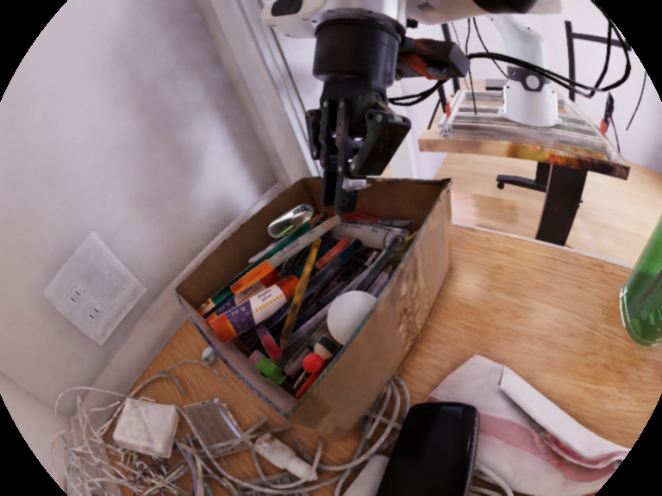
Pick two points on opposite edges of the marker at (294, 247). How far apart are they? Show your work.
Actual size ≈ 8.7 cm
Endpoints: (270, 264), (339, 216)
Size in pixels = √((339 - 270)² + (264 - 216)²) = 84 px
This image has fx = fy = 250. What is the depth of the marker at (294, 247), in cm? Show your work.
Distance from the camera = focal length · actual size / size in pixels = 250 · 8.7 / 84 = 25.9 cm
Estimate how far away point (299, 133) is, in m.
0.33
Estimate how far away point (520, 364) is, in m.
0.16
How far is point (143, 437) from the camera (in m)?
0.16
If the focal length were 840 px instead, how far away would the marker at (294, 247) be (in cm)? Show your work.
Distance from the camera = focal length · actual size / size in pixels = 840 · 8.7 / 84 = 87.0 cm
